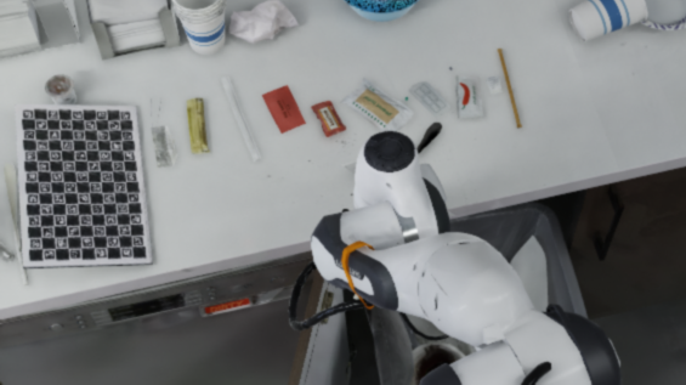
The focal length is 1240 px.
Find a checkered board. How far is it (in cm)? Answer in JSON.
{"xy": [90, 165], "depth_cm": 202.9}
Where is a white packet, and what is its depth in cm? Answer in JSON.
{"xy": [465, 108], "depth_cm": 211.3}
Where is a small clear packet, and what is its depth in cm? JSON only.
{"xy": [159, 132], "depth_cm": 209.4}
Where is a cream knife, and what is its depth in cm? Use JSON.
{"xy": [11, 175], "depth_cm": 205.7}
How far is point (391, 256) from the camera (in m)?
1.450
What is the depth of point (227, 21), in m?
2.210
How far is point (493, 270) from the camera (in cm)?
131.3
